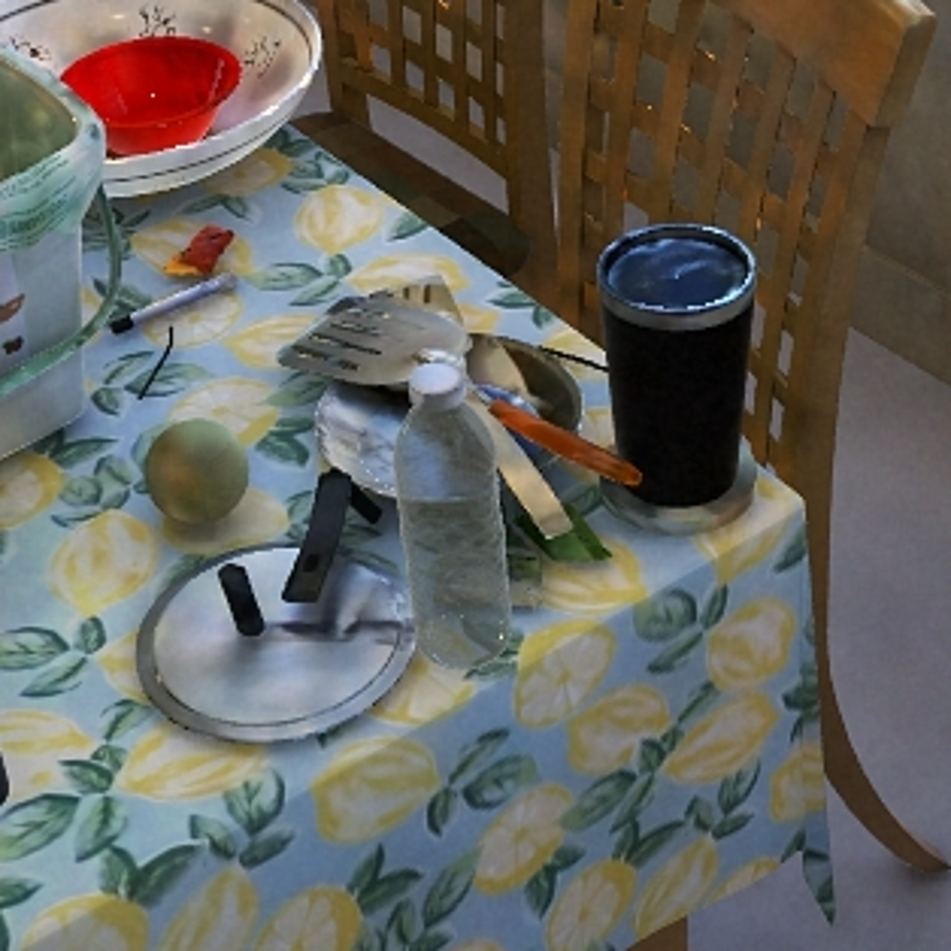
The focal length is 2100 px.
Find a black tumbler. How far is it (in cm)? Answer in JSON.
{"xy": [664, 404], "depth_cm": 122.9}
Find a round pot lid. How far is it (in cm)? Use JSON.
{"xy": [301, 634], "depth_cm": 121.0}
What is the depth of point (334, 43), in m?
2.325
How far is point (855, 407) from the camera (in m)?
2.588
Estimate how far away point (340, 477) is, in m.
1.261
